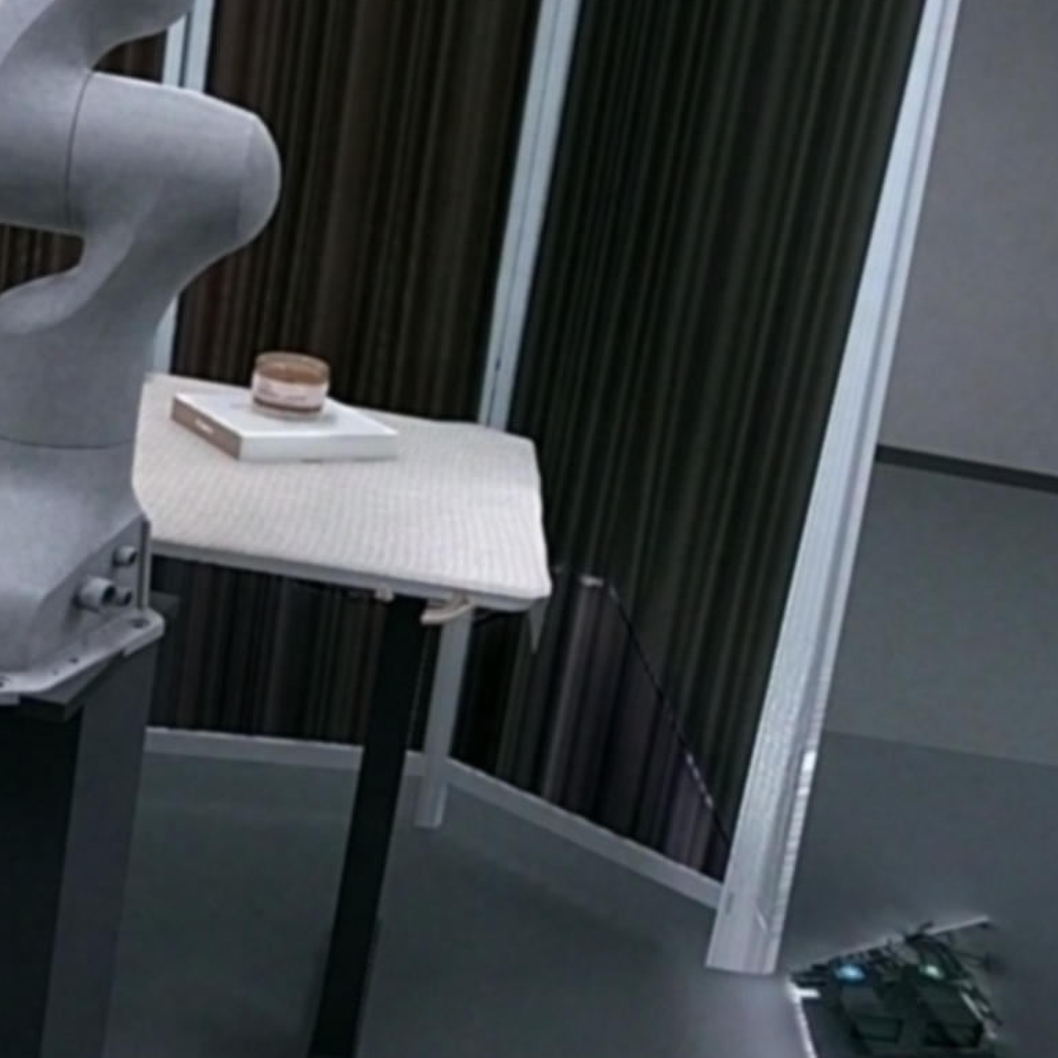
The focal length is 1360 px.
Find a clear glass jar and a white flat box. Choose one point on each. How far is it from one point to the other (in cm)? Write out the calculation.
Clear glass jar: at (302, 383), depth ≈ 155.1 cm
White flat box: at (230, 432), depth ≈ 148.3 cm
Gap across the image ≈ 8.3 cm
Depth gap = 155.1 − 148.3 = 6.8 cm
Distance = √(gap across the image² + depth gap²) = √(8.3² + 6.8²) = 10.7 cm
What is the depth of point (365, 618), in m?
2.149
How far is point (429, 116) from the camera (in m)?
1.988
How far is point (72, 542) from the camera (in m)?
0.910
